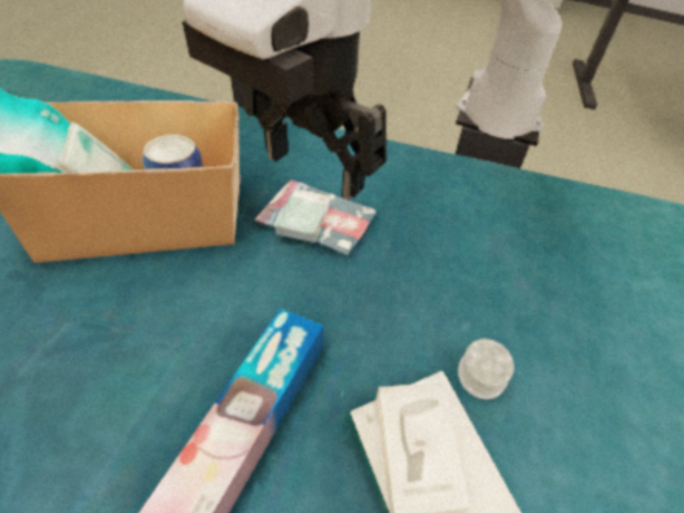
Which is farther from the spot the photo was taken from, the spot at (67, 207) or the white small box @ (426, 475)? the spot at (67, 207)
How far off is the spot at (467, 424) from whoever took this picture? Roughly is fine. 0.47 metres
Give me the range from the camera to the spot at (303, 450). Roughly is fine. 0.48 metres
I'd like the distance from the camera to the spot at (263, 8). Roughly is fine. 0.27 metres
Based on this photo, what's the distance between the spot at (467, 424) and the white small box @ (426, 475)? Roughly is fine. 0.08 metres
